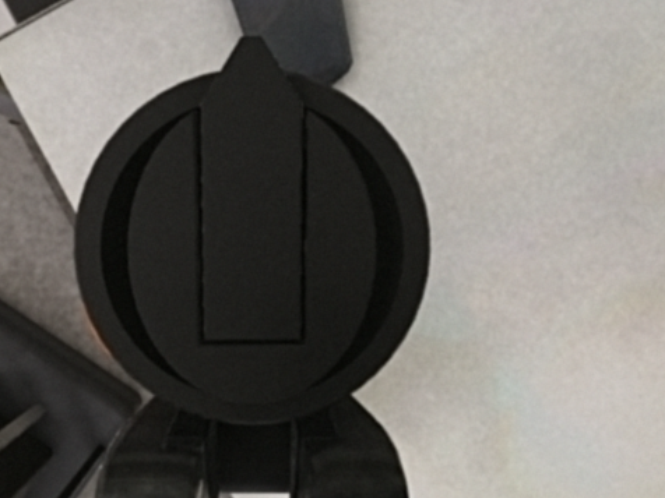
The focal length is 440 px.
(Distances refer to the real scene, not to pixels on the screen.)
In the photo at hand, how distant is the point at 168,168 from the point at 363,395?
300 mm

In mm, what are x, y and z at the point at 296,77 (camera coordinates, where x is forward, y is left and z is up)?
(90, 8, 34)

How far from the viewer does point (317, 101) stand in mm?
91

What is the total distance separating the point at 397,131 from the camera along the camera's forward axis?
0.345 metres

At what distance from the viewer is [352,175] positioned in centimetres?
9.1

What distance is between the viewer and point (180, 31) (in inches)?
12.43

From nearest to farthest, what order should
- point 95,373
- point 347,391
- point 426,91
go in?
point 347,391, point 426,91, point 95,373

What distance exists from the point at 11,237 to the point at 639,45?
130.6 cm

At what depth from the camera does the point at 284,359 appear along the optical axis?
90 mm

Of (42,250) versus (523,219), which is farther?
(42,250)

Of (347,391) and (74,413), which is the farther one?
(74,413)

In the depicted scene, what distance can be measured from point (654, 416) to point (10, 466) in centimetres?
113.2

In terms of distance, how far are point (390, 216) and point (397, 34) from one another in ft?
0.932

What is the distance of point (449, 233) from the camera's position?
354 millimetres

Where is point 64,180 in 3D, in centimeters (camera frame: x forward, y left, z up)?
(30.5, 20.2, 5.2)

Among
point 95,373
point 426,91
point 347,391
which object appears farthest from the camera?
point 95,373

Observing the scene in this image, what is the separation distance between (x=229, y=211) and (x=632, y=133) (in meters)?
0.379

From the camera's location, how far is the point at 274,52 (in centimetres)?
31.7

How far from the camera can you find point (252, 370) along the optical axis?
89mm

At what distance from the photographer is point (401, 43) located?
34.2cm

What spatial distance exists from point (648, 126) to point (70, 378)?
1181mm

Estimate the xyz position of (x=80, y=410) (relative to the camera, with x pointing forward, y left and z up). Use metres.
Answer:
(1.016, 0.648, -0.415)

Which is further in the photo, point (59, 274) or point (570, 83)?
point (59, 274)
